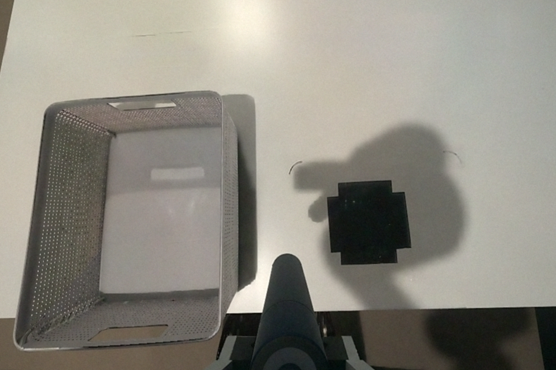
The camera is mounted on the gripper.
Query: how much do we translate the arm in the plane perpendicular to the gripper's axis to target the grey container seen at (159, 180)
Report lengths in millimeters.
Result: 257 mm to the left, 61 mm up.
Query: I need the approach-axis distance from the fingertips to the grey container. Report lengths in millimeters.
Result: 349 mm.
